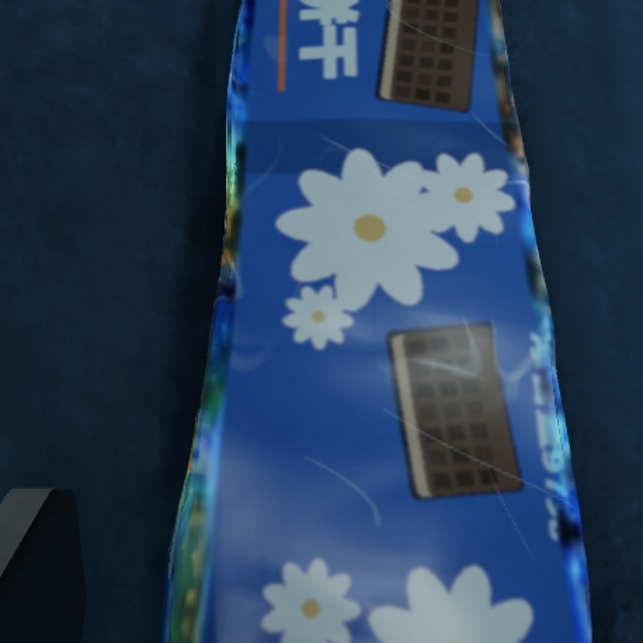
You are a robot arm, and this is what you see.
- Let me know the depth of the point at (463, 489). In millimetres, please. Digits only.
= 117
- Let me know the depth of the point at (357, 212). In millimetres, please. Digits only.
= 134
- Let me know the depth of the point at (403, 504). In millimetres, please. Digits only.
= 115
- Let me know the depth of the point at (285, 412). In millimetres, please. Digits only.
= 119
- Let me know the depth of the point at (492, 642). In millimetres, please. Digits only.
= 109
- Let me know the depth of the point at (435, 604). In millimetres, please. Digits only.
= 110
